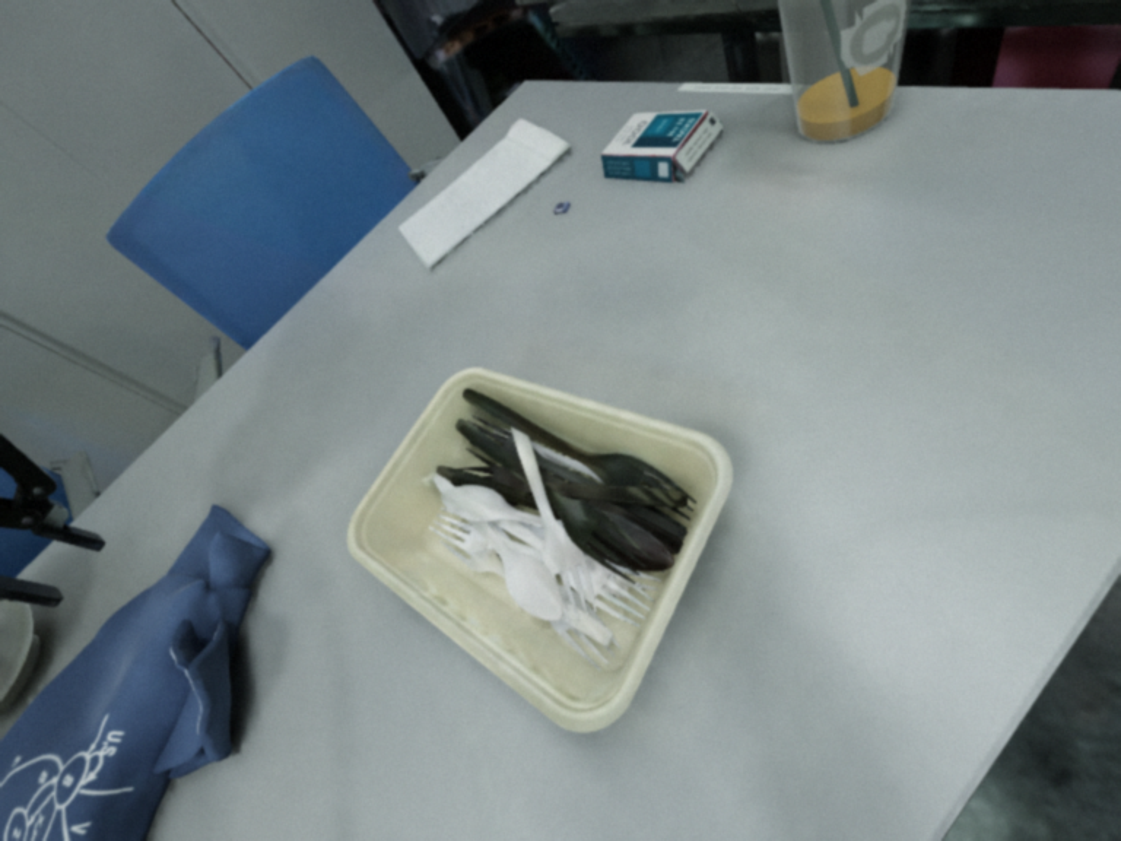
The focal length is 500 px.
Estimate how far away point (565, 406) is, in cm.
31.4
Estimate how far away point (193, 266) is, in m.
0.834
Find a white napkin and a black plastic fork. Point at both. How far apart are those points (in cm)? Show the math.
White napkin: pixel (510, 162), depth ≈ 60.7 cm
Black plastic fork: pixel (588, 519), depth ≈ 28.4 cm
Offset across the image ≈ 37.7 cm
Depth offset = 60.7 − 28.4 = 32.3 cm
Straight-line distance = √(offset across the image² + depth offset²) = √(37.7² + 32.3²) = 49.6 cm
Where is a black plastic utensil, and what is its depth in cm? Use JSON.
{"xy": [656, 548], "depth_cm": 26.4}
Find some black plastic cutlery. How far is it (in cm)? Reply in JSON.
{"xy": [594, 462], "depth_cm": 30.8}
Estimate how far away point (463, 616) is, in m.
0.274
